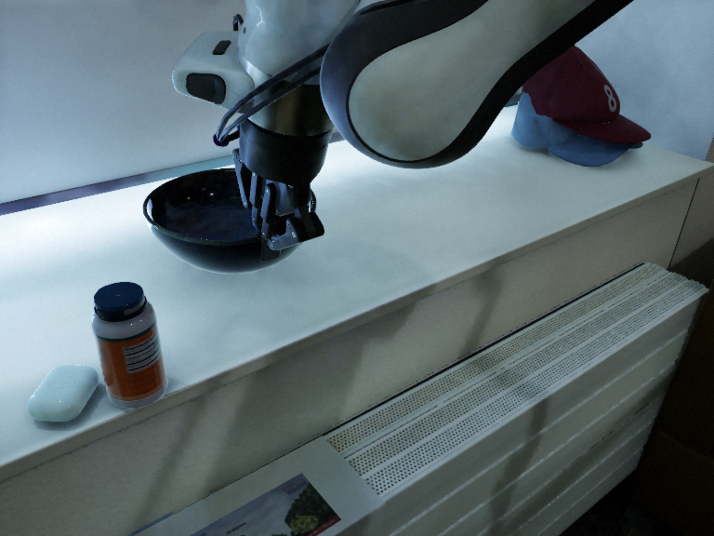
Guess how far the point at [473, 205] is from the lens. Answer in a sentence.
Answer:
The camera sees the point at [473, 205] at a depth of 90.6 cm.
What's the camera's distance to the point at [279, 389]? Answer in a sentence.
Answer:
The distance between the lens and the point at [279, 389] is 65.0 cm.
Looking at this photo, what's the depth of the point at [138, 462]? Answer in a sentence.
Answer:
Along the camera's viewing axis, the point at [138, 462] is 57.1 cm out.
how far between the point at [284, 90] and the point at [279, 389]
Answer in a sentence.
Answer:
The straight-line distance between the point at [284, 90] and the point at [279, 389] is 35.5 cm.
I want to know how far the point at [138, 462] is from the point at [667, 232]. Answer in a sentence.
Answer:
Measured in 3D, the distance from the point at [138, 462] to the point at [667, 232] is 101.1 cm.
